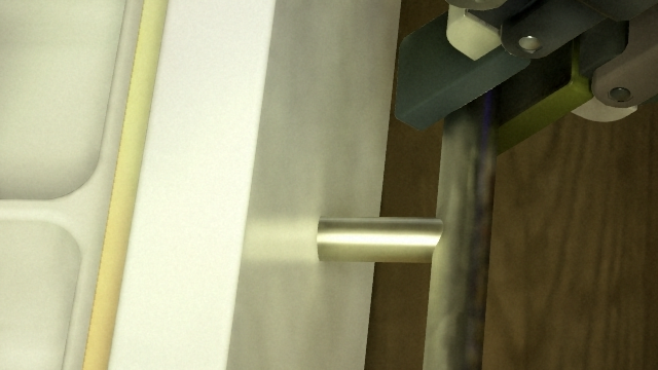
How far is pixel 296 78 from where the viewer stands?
511 mm

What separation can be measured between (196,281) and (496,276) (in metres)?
1.004

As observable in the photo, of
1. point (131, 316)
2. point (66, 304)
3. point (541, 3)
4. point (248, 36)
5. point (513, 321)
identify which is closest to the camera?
point (131, 316)

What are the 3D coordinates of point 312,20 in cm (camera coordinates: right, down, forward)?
(-0.3, -3.4, 52.9)

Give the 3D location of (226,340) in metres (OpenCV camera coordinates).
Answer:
(-0.018, 0.027, 0.445)

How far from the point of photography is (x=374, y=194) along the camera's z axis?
0.625 metres

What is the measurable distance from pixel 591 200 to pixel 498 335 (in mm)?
102

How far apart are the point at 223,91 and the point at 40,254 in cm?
8.3

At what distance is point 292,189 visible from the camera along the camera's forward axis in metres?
0.508

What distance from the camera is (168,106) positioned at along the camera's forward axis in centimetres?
47.5

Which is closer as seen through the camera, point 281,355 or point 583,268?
point 281,355

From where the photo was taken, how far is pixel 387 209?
1.484 meters

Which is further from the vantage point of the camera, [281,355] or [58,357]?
[58,357]

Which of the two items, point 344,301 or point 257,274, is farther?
point 344,301

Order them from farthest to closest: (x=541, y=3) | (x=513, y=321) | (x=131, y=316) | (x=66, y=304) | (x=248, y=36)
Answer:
(x=513, y=321)
(x=66, y=304)
(x=541, y=3)
(x=248, y=36)
(x=131, y=316)

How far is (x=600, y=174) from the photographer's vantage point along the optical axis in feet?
4.855

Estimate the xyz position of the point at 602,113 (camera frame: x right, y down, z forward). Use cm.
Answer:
(5.9, -1.5, 55.3)

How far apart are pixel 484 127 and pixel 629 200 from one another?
92.9cm

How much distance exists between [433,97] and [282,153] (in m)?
0.063

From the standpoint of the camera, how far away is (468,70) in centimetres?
54.1

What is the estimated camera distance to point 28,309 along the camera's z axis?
0.554 metres

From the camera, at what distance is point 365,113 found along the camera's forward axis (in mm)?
608

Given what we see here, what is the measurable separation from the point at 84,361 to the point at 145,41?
0.240 ft
